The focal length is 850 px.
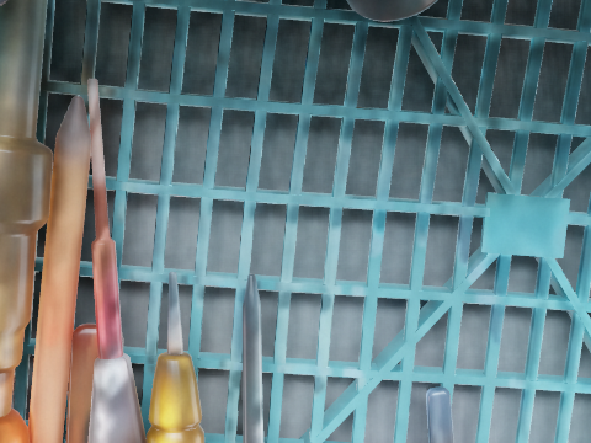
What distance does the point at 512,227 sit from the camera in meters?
0.178

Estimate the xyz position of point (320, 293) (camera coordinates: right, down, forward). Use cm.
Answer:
(0.5, 1.5, 17.8)

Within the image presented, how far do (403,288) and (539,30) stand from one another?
0.196 feet

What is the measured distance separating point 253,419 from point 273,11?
0.083m

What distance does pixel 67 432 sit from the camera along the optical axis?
176mm

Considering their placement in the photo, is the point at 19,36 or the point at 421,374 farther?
the point at 421,374

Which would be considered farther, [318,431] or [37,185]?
[318,431]

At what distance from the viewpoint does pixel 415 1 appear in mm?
153

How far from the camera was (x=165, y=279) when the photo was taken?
17.6 centimetres

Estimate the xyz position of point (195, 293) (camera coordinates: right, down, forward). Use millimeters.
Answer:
(-21, 15, 177)

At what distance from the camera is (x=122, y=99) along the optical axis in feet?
0.558

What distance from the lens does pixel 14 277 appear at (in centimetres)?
16.0

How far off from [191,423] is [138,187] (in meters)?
0.049

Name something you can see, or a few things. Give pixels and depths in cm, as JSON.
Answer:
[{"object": "orange pencil", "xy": [62, 321], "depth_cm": 16.9}, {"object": "light blue plastic basket", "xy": [507, 233], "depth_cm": 17.8}, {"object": "translucent screwdriver", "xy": [107, 385], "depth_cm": 17.0}]

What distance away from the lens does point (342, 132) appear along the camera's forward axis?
173mm

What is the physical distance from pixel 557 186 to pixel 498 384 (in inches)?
1.75

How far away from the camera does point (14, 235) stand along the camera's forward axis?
159mm

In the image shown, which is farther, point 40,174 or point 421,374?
point 421,374
